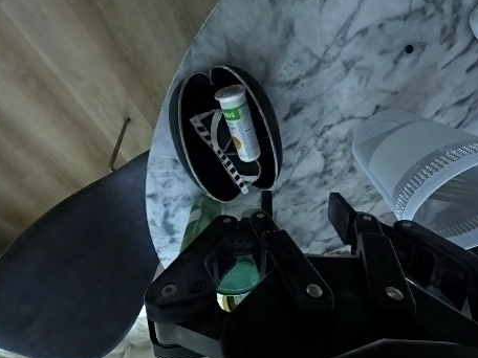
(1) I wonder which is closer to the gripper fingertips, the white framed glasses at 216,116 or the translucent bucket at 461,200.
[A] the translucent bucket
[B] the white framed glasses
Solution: B
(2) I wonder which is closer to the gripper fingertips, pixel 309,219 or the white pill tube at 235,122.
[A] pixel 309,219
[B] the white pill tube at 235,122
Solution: B
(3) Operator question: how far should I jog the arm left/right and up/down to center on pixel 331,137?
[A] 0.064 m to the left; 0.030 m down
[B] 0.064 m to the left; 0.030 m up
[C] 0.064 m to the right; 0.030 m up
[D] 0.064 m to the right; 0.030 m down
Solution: C
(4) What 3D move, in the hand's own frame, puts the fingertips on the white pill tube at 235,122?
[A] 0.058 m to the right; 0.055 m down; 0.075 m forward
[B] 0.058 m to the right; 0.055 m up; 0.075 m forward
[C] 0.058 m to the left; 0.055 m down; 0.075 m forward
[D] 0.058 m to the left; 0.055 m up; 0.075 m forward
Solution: D
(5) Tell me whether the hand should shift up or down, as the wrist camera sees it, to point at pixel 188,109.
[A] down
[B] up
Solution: B
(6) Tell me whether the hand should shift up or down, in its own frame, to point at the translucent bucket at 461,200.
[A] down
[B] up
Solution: A
